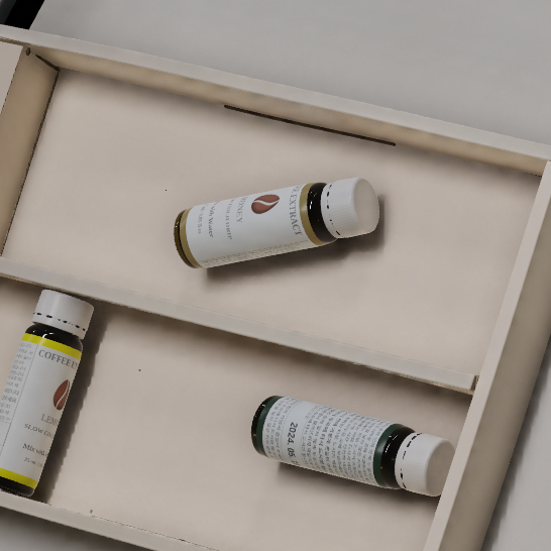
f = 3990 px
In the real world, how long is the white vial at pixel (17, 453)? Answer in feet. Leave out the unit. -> 0.2
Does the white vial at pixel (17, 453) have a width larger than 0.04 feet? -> yep
